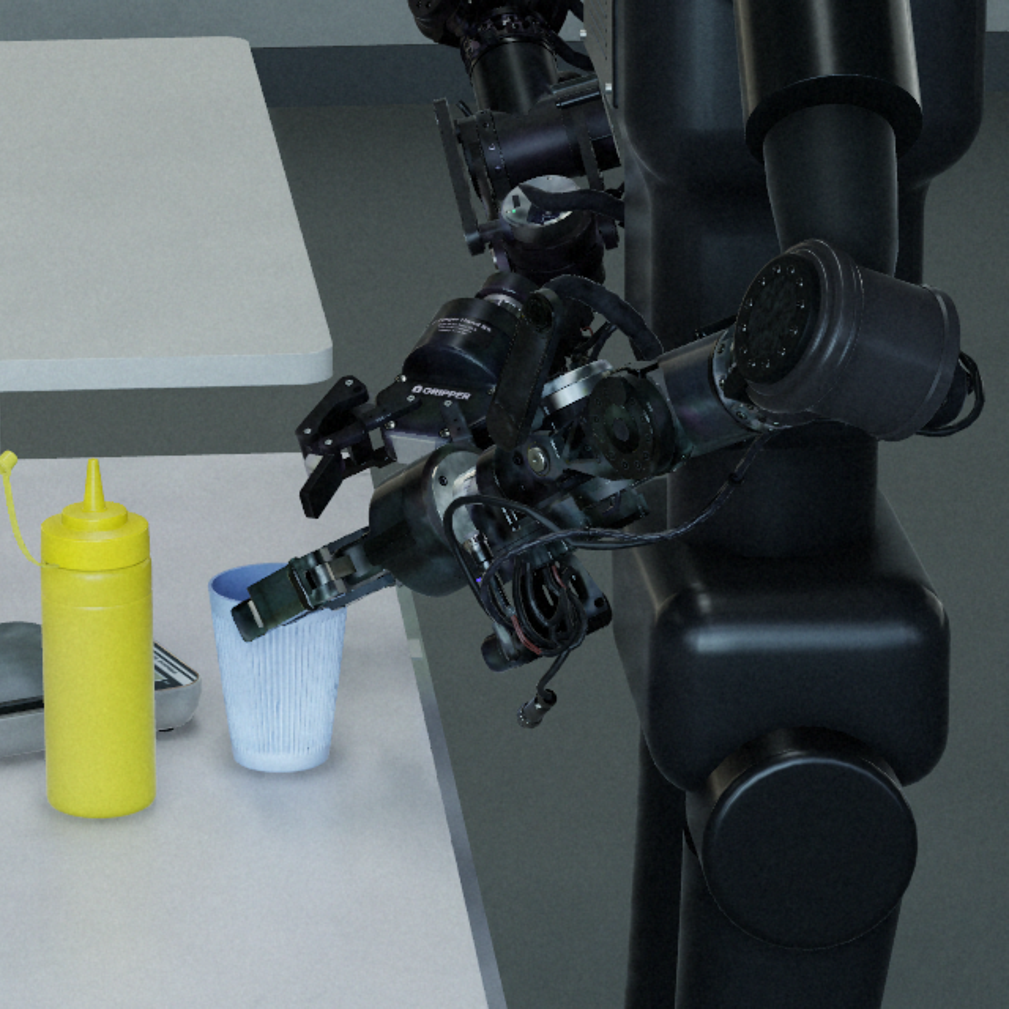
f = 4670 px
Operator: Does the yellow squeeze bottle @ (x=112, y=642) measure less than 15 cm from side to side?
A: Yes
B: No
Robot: A
